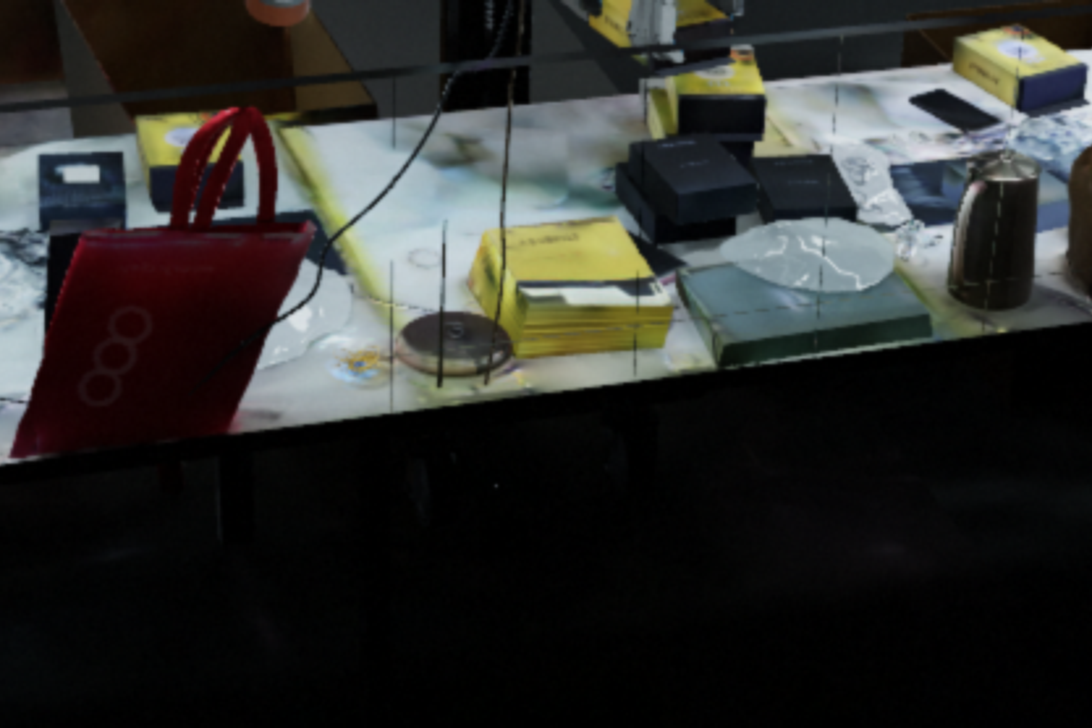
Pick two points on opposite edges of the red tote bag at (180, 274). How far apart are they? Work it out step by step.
Real span: about 46.5 cm
Edges: (105, 444), (255, 107)
Span in pixels = sqrt((255 - 105)^2 + (444 - 107)^2) = 369 px
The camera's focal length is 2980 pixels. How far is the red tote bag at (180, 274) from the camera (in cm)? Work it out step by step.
Distance = focal length * real span / span in pixels = 2980 * 46.5 / 369 = 375.5 cm
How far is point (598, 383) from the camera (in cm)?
385.4
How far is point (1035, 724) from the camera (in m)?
4.521
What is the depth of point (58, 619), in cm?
457.0
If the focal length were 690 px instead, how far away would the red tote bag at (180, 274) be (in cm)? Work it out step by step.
Distance = focal length * real span / span in pixels = 690 * 46.5 / 369 = 87.0 cm
